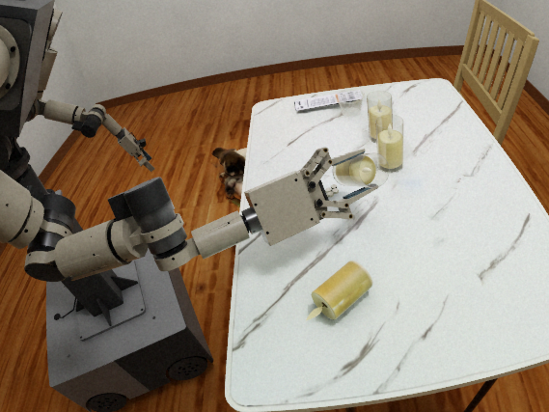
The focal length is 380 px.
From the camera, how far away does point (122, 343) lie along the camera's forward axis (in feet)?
3.452

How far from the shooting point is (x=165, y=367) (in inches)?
44.24

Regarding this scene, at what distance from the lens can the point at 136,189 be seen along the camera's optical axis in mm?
473

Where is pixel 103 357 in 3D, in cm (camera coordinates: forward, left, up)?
(102.5, 52.1, -45.5)

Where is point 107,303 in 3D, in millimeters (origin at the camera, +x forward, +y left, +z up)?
(1126, 536, -310)

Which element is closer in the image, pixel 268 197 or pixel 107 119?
pixel 268 197

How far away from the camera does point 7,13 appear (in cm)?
53.2

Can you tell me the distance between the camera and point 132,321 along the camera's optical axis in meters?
1.108

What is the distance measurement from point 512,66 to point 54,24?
147.7 cm

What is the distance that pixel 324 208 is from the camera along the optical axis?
561mm

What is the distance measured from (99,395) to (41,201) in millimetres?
816

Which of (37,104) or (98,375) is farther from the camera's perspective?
(37,104)

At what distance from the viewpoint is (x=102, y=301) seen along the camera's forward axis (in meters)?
1.114

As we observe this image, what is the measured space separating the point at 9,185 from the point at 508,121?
1.352 metres

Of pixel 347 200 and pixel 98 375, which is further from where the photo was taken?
pixel 98 375

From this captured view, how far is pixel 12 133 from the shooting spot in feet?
2.173

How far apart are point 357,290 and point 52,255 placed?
46.7 cm
